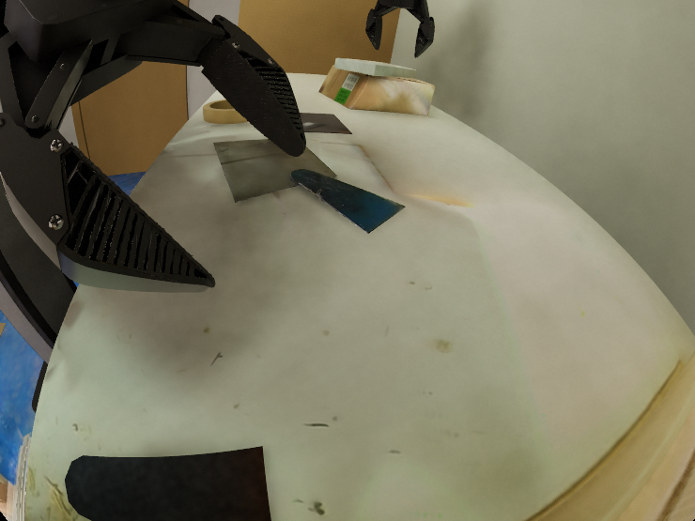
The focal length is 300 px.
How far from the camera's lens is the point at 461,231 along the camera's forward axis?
22.6 cm

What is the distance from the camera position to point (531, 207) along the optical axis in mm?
295

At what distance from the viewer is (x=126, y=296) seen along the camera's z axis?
131 mm

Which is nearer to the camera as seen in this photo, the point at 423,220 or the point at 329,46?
the point at 423,220

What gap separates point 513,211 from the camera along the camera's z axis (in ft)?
0.906

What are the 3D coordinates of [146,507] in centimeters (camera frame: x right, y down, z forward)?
(-7.1, 8.7, 6.2)

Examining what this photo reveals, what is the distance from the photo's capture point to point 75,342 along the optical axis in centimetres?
10.2

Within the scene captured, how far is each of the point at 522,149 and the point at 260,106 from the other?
1.617ft

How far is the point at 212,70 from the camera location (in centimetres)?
13.0

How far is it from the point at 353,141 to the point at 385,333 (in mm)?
283

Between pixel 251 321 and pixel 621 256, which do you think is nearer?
pixel 251 321

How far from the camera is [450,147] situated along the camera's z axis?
1.344 feet

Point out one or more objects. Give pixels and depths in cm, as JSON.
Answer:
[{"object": "dark rectangular sheet", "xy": [314, 120], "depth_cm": 40.5}, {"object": "pale grey rectangular slab", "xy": [346, 65], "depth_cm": 46.4}, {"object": "dark blue scraper", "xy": [349, 203], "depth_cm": 22.8}, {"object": "parcel", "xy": [352, 94], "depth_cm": 50.1}]

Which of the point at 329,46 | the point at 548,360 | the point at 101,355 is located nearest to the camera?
the point at 101,355

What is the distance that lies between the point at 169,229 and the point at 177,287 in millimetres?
115

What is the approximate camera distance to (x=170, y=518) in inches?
2.43

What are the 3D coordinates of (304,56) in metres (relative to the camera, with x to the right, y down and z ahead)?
(-0.156, -0.736, 0.893)

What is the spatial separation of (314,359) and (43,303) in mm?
551
